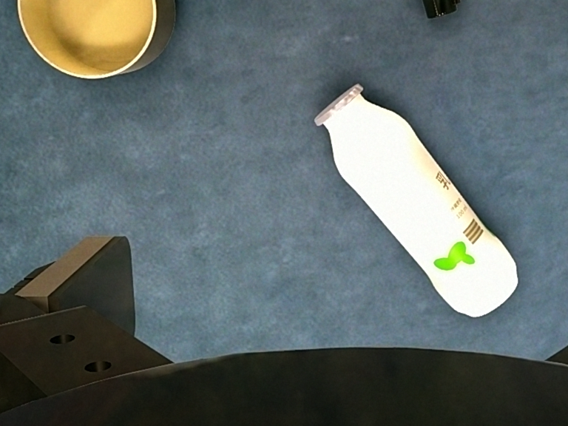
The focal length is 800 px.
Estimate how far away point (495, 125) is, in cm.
38.3
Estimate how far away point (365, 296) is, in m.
0.404
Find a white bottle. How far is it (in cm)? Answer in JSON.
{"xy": [460, 278], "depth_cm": 36.2}
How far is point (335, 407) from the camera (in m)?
0.025
